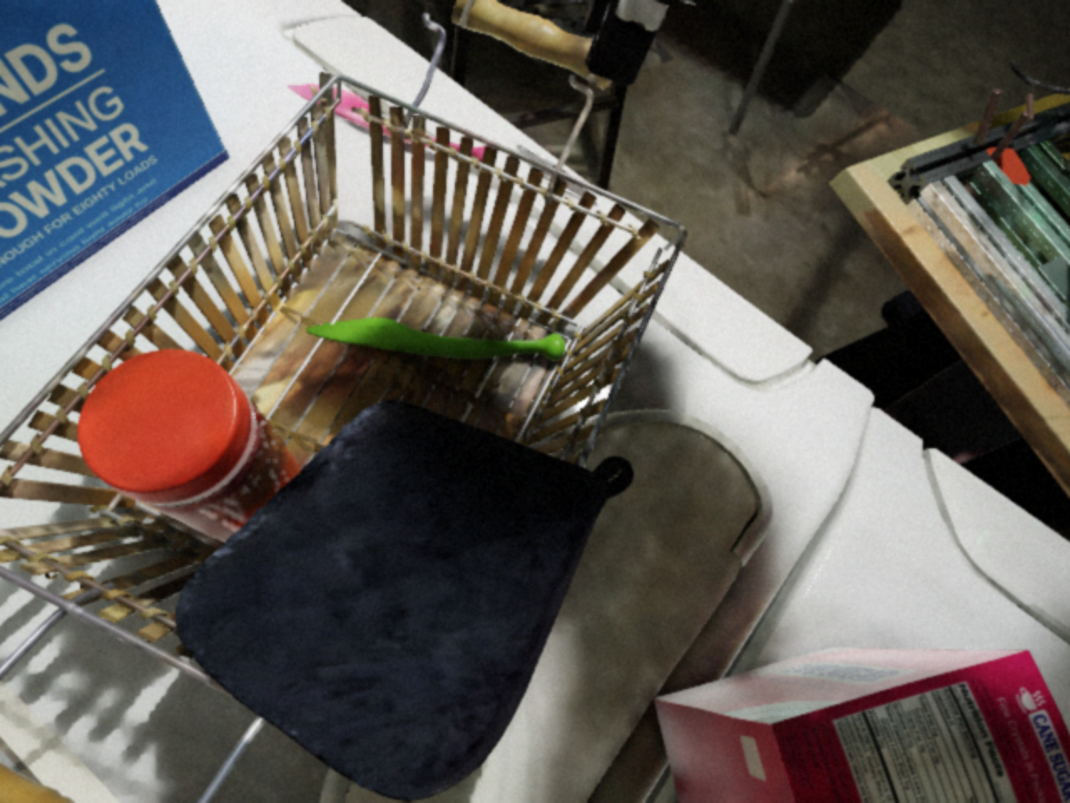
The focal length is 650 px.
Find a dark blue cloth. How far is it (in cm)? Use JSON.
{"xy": [457, 583], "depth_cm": 28.9}
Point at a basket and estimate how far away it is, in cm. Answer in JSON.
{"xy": [310, 430], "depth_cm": 41.3}
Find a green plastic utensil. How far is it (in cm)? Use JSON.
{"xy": [458, 348], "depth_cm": 43.4}
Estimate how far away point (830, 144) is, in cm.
189.1
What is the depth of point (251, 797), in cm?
33.7
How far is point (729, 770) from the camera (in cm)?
28.3
